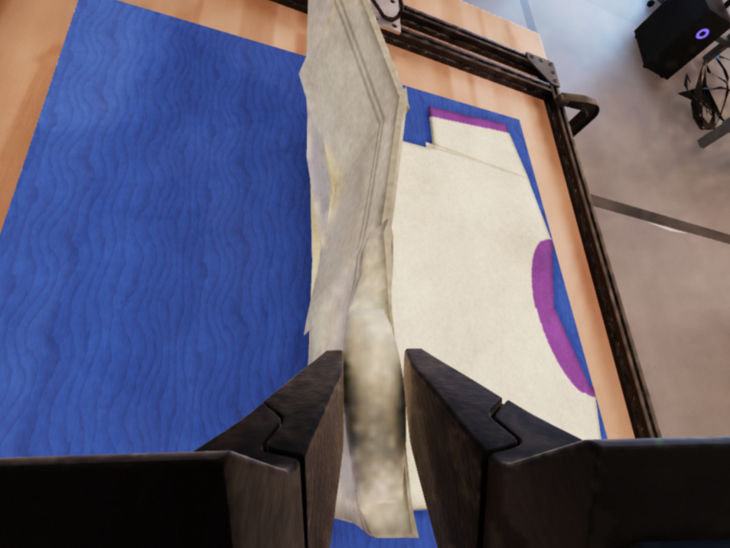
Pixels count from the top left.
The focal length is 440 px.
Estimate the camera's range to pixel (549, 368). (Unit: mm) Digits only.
389

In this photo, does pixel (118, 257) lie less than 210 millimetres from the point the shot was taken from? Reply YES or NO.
NO

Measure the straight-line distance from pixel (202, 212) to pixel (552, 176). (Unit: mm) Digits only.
533

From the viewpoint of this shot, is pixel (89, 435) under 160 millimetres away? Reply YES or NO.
NO

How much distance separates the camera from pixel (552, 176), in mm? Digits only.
662

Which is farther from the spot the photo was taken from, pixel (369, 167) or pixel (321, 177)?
pixel (321, 177)

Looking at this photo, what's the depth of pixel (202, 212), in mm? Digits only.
330

